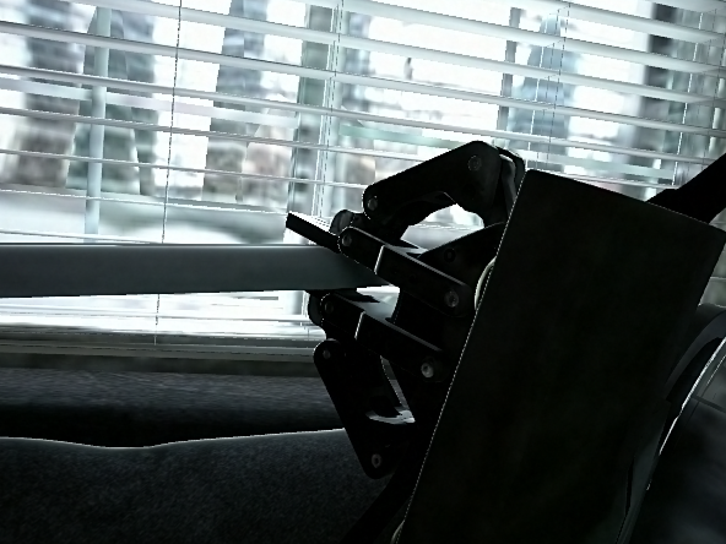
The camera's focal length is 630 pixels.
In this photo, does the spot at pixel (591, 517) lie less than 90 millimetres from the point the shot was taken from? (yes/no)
no
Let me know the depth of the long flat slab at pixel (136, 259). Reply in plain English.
The long flat slab at pixel (136, 259) sits 225 millimetres from the camera.
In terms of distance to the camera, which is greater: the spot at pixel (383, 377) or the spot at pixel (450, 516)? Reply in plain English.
Looking at the spot at pixel (383, 377) and the spot at pixel (450, 516), the one further back is the spot at pixel (383, 377).
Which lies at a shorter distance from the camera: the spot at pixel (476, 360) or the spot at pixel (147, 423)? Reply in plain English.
Of the two, the spot at pixel (476, 360) and the spot at pixel (147, 423), the one nearest the camera is the spot at pixel (476, 360).
